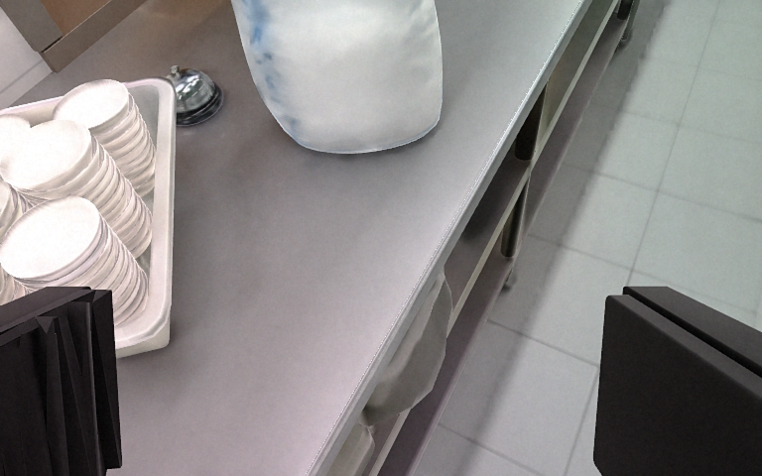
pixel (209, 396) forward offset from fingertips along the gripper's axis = 0.363 meters
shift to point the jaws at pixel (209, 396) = 0.148 meters left; 0.188 meters down
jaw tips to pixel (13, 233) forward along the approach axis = 0.321 meters
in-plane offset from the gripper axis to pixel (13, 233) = 0.274 meters left; 0.034 meters down
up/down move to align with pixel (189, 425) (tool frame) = 0.207 meters down
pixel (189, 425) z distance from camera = 0.458 meters
